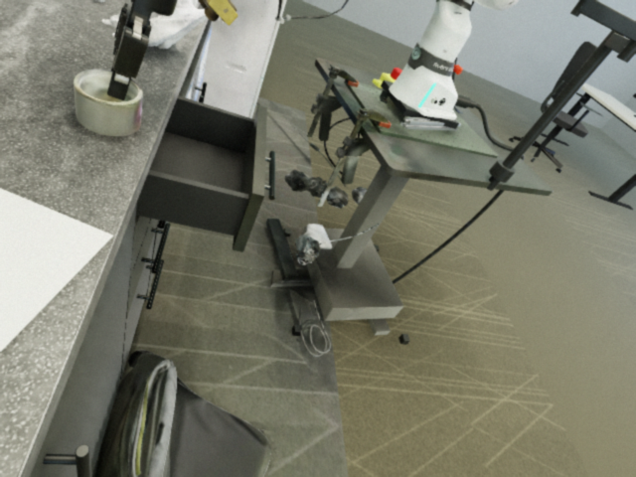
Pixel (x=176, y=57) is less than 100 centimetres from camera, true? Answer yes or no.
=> Yes.
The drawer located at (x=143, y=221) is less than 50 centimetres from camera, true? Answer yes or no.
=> No.
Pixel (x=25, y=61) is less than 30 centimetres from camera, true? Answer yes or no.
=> No.
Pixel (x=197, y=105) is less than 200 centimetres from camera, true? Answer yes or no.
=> Yes.
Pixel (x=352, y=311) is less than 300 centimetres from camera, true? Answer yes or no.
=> Yes.
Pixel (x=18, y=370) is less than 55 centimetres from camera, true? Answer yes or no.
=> Yes.
